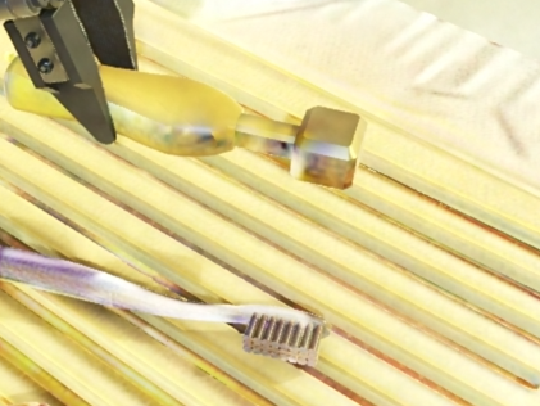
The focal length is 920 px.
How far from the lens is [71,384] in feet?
1.05

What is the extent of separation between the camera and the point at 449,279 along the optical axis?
36.0 centimetres

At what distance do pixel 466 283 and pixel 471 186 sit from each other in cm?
5.6

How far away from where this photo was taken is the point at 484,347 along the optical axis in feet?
1.11

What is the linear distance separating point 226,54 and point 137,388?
20.1cm

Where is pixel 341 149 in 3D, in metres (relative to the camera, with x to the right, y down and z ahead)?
(0.025, -0.018, 0.326)

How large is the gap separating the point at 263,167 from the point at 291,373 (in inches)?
4.33

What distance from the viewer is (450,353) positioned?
1.089 feet

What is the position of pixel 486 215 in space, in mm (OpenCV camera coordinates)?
(91, 6, 390)

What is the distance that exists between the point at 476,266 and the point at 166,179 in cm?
13.7

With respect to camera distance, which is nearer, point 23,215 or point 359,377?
point 359,377

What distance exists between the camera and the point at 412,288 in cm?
35.4

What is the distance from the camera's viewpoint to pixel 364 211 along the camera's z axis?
0.39m

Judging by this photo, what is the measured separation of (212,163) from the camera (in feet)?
1.35

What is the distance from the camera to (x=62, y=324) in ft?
1.17

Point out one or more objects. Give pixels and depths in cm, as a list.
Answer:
- hammer [162,99]: 34.1 cm
